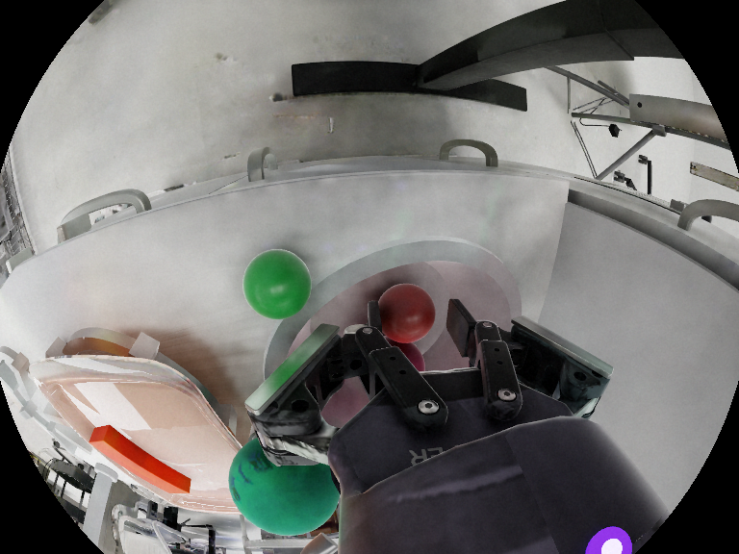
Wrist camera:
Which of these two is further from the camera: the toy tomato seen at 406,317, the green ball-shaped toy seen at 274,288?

the toy tomato

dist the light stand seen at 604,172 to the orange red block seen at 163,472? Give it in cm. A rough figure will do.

111cm

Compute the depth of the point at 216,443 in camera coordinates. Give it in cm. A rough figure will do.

12cm

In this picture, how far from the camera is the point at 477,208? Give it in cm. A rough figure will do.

12cm

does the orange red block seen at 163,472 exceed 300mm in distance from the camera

no

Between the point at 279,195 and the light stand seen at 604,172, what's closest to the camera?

the point at 279,195

